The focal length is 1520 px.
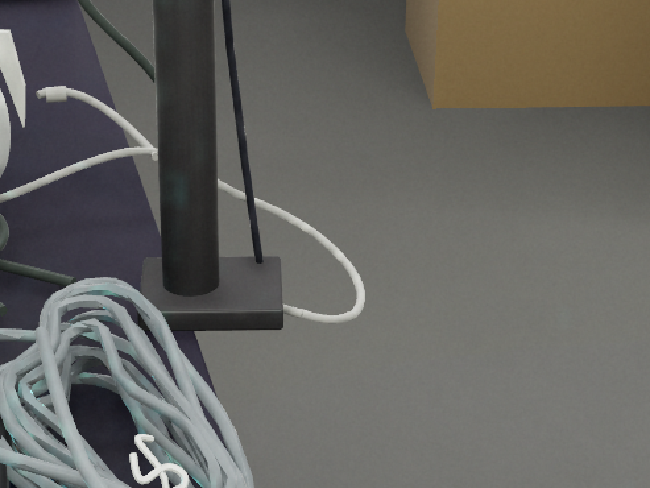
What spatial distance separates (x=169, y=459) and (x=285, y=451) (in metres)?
1.354

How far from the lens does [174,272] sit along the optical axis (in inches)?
28.85

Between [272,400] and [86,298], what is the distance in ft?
4.641

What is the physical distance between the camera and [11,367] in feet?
2.070

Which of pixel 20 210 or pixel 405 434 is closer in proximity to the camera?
pixel 20 210

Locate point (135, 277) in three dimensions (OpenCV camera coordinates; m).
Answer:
(-0.097, 0.017, 0.777)

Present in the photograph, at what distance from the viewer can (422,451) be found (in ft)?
6.453

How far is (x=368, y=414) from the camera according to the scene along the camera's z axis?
204.0 cm

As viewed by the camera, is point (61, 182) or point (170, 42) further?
point (61, 182)

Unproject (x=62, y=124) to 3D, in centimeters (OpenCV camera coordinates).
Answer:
(-16.4, -7.5, 94.9)

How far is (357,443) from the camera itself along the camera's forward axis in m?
1.980

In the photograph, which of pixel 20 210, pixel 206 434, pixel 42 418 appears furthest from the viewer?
pixel 20 210

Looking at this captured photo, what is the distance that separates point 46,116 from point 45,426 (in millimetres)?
350

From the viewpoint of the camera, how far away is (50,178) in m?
0.823

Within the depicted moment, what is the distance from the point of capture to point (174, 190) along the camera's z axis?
2.334 ft

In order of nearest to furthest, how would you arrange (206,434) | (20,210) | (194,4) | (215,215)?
(206,434)
(194,4)
(215,215)
(20,210)

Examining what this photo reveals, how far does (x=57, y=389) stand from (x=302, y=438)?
1.422m

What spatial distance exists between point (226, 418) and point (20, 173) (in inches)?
13.33

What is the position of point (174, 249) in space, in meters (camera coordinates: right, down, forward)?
(-0.072, 0.003, 0.727)

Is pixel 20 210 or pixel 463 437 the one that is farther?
pixel 463 437

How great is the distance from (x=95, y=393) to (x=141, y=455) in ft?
0.175

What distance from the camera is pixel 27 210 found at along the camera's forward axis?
2.764ft

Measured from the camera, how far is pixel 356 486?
1900 mm
